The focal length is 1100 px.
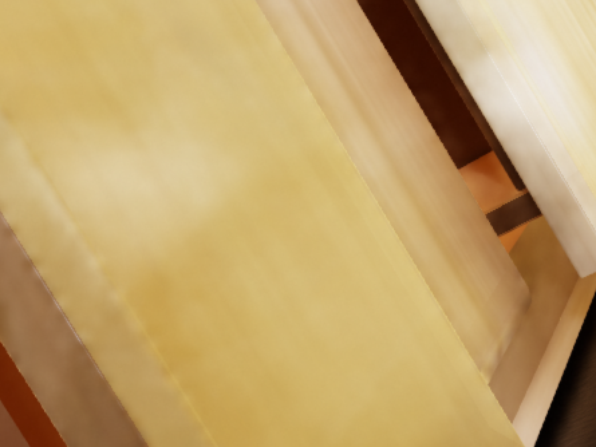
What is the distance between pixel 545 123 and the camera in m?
0.432

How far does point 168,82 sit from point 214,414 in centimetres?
7.1

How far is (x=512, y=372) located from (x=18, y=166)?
0.996ft

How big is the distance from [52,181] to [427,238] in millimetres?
221

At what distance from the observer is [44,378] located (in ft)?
0.565

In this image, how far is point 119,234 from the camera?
181 millimetres

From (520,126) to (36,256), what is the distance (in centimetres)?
29.4

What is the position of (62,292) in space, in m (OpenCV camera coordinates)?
(-0.036, 0.011, 0.168)

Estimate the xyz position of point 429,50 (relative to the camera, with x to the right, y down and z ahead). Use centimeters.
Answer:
(8.4, -11.1, 71.5)

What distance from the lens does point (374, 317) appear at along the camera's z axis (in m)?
0.241

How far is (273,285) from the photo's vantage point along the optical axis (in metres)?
0.213

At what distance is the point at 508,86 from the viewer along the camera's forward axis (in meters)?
0.428

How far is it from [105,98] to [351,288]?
73 mm

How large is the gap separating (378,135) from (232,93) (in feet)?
0.505

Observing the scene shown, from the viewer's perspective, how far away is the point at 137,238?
0.605 feet

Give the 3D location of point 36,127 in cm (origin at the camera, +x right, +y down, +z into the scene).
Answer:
(-4.2, -1.5, 17.6)

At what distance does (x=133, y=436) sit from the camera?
0.554 ft

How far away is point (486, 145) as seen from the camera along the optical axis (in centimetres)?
71.9
